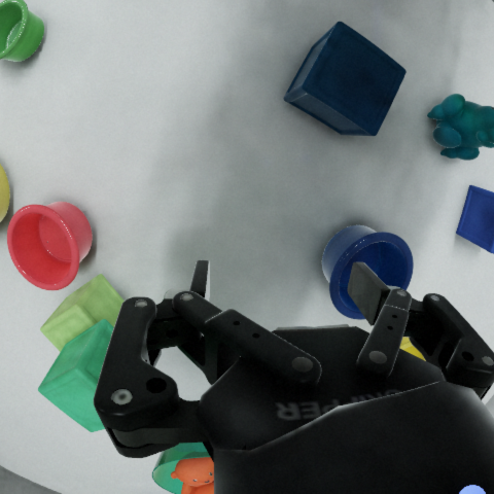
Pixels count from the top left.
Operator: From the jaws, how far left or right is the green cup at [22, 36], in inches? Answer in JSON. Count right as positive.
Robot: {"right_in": -7}
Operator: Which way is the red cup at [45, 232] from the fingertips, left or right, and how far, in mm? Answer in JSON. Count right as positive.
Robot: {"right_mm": -190}
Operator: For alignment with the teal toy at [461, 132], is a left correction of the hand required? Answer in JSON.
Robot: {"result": false}
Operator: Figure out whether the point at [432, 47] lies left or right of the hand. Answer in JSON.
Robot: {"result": "right"}
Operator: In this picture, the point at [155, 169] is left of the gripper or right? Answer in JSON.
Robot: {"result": "left"}
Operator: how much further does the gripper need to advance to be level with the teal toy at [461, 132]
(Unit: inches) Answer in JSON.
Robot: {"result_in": 1}
